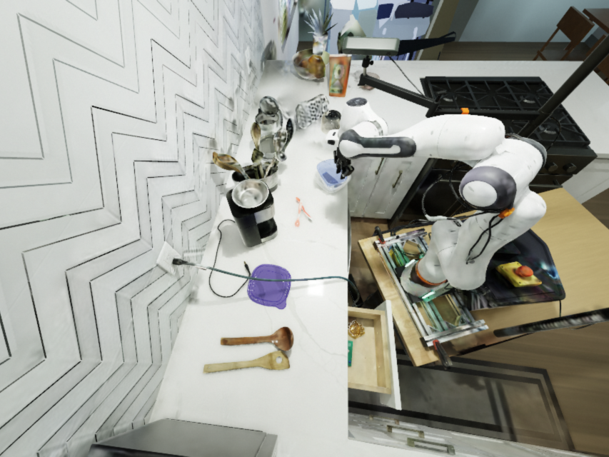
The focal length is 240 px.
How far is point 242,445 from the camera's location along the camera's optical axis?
0.582 metres

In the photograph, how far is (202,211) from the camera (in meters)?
0.986

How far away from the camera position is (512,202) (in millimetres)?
588

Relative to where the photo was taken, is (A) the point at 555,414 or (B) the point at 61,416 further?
(A) the point at 555,414

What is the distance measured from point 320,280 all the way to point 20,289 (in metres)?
0.844

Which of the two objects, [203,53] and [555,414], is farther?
[555,414]

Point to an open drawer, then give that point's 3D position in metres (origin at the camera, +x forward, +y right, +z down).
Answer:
(380, 378), at (0.972, 0.284, 0.589)

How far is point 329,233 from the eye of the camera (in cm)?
111.6

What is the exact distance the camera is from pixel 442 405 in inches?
61.83

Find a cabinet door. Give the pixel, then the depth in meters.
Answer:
(395,168), 1.614 meters

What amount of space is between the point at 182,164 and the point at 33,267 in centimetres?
52.4

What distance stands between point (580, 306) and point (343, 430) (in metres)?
1.191

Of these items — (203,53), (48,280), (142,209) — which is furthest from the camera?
(203,53)

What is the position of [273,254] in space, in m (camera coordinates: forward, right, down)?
(1.052, -0.150, 0.116)

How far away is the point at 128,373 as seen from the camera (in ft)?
2.019

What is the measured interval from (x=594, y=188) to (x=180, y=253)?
242.1 centimetres

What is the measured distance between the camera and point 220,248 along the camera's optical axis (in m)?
1.056

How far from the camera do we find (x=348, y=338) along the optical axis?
1.077 meters

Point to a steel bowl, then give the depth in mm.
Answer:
[252,196], 895 mm

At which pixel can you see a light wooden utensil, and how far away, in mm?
[269,360], 836 mm

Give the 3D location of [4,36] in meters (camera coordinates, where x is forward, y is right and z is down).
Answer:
(0.304, -0.434, -0.276)
